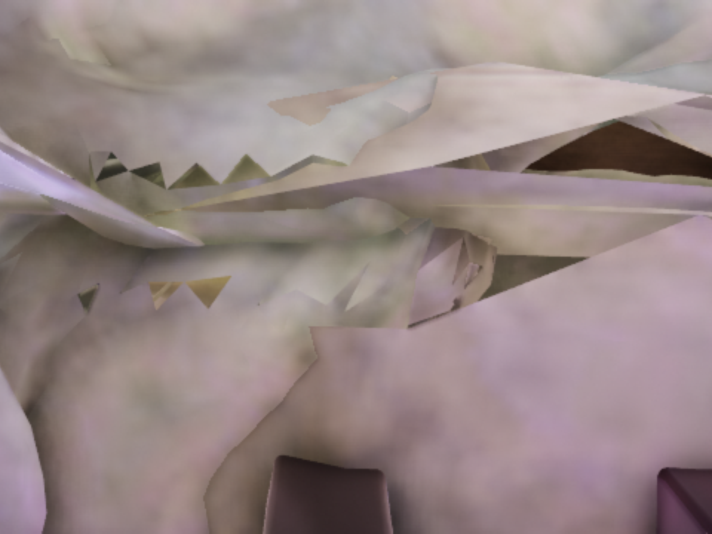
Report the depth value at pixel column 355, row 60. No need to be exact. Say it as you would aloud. Three inches
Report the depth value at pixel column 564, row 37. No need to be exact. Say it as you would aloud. Four inches
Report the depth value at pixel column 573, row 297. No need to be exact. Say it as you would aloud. Three inches
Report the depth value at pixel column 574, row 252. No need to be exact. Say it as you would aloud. Four inches
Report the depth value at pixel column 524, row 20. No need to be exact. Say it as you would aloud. Four inches
